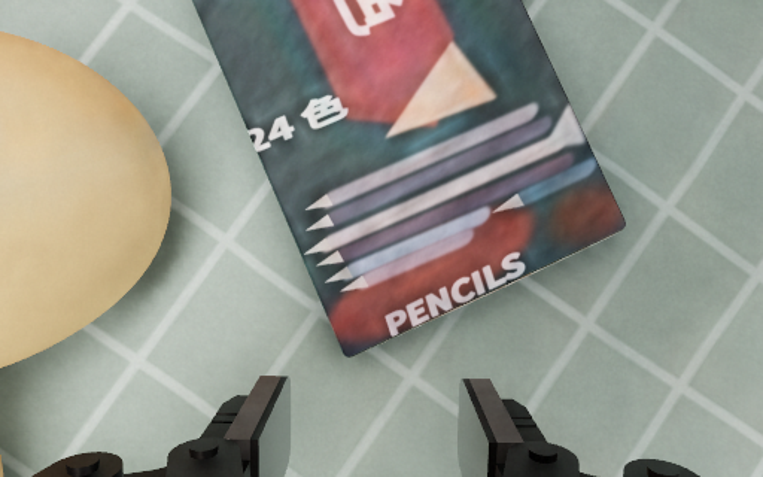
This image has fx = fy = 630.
> The surface at x=468, y=81: left or right of the hand?
right
> Would the tool's pointing direction hit within 2 centimetres of the surface at x=519, y=257? (yes/no)
No.
> From what the wrist cam shows, up or down to be dead-on the surface at x=248, y=40?
up
